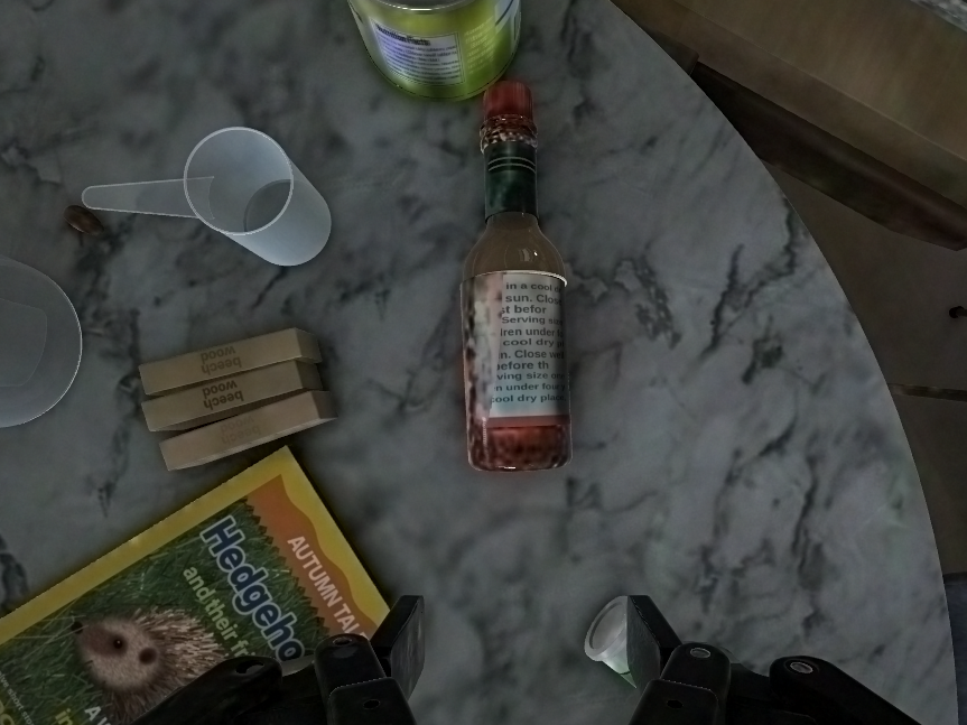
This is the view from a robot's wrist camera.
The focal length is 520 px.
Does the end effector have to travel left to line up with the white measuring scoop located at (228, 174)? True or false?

true

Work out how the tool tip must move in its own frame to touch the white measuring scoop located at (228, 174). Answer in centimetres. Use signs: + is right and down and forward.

[-14.0, -17.6, 8.4]

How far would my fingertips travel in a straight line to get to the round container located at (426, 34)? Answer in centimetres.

23.9

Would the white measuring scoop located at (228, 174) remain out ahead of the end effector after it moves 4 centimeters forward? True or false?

true

